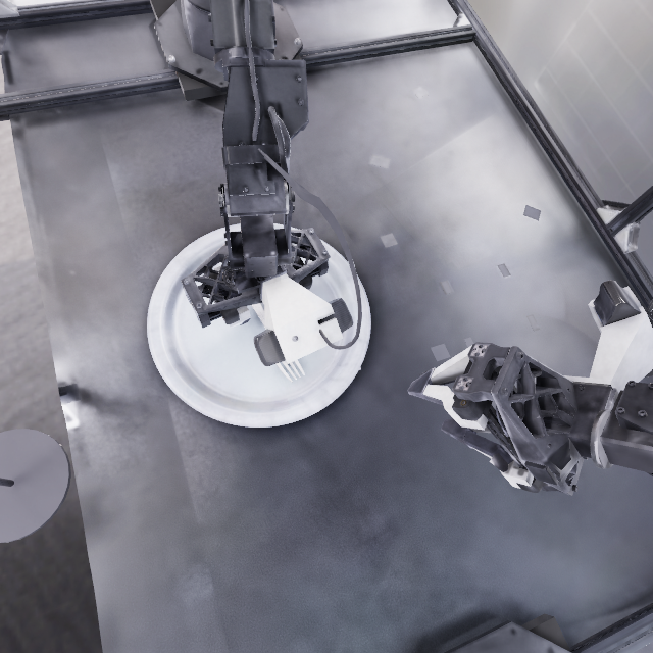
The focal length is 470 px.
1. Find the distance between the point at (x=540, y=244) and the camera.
About 676 mm
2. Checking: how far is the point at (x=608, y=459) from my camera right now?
About 319 mm
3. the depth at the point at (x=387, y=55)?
About 789 mm
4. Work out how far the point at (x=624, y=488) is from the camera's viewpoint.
About 554 mm
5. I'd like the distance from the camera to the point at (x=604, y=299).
About 352 mm
